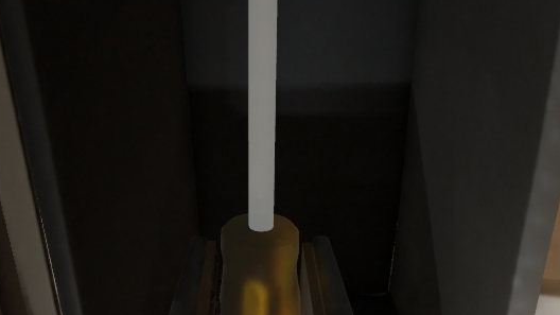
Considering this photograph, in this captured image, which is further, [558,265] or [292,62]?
[558,265]

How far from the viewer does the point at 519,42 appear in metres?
0.11

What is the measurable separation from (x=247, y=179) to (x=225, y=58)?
0.06m

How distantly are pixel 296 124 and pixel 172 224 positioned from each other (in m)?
0.08

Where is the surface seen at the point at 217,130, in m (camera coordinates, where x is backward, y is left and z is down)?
(-0.211, 0.032, -0.013)

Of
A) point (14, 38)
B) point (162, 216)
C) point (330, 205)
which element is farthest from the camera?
point (330, 205)

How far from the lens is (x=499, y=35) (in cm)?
12.1

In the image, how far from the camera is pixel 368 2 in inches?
7.37

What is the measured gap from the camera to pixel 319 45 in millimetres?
194

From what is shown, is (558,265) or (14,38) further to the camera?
(558,265)

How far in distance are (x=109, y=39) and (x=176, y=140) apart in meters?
0.07

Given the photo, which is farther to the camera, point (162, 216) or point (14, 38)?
point (162, 216)

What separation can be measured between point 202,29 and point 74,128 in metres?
0.09

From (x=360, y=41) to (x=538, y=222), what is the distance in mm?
112

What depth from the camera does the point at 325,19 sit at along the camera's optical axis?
0.625ft

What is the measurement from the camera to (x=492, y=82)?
0.13 m

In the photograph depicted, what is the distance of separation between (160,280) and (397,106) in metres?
0.14

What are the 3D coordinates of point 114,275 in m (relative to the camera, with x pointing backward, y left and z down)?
(-0.147, 0.059, 0.042)

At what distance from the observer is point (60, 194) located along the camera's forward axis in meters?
0.12

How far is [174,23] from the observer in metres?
0.18

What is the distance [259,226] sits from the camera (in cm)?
9.6

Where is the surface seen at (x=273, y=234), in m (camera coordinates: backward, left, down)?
(-0.095, 0.002, 0.017)

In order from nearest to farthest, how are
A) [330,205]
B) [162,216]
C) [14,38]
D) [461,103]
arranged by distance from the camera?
[14,38] < [461,103] < [162,216] < [330,205]
